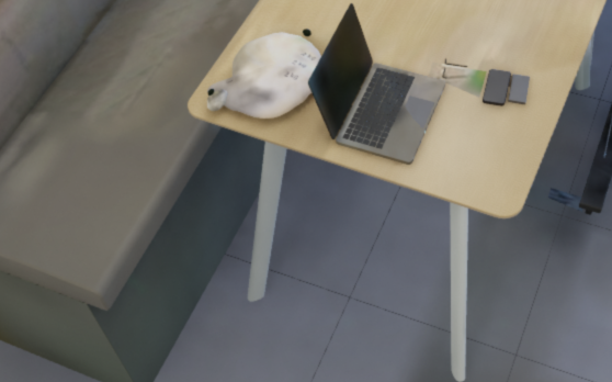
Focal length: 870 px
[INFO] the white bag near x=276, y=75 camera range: 2.3 meters.
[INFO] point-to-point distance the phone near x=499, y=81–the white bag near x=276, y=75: 0.6 meters.
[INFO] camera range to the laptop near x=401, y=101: 2.2 meters.
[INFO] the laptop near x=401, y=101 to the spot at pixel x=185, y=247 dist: 1.0 meters.
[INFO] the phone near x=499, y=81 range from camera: 2.3 meters.
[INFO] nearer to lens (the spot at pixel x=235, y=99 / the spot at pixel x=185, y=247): The spot at pixel x=235, y=99.
